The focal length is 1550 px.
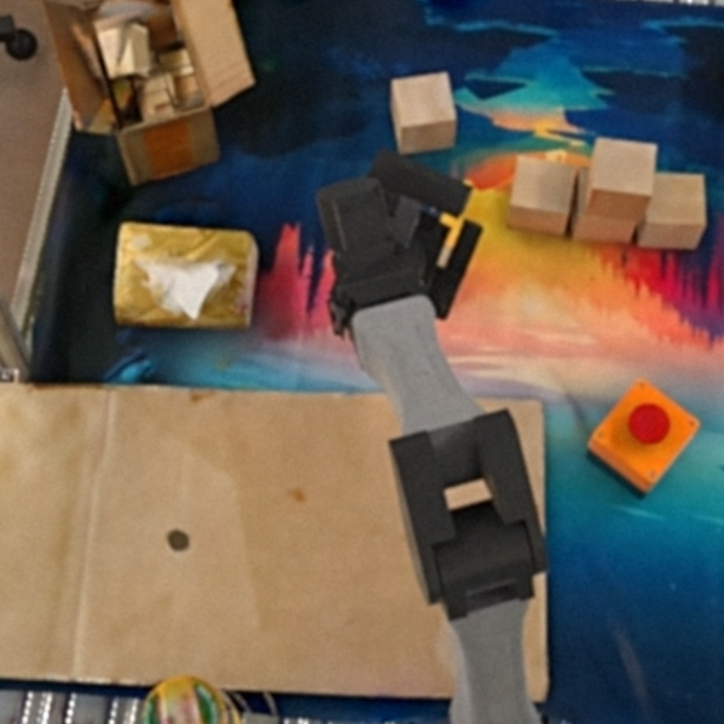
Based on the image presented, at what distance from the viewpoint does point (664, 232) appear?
1574 millimetres

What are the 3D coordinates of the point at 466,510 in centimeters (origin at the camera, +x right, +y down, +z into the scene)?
(7.5, 10.5, 111.7)

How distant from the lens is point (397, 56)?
1.69 m

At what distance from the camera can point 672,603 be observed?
147.8cm

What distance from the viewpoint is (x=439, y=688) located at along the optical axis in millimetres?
1443

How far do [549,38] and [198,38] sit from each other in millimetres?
399

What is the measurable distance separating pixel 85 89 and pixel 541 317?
20.27 inches

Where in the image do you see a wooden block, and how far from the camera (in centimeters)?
[437, 113], 159.7 centimeters

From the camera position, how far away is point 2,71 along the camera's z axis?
8.337ft

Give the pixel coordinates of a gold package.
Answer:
(168,274)

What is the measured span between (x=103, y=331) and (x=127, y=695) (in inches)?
14.41

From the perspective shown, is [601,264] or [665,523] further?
[601,264]

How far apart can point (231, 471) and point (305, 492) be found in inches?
2.96

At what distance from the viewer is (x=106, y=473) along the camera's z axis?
4.942 feet

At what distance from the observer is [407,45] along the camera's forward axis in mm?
1696

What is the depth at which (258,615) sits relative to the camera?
4.797 ft

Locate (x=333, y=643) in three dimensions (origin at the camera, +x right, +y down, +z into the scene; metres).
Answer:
(-0.027, 0.260, 1.456)
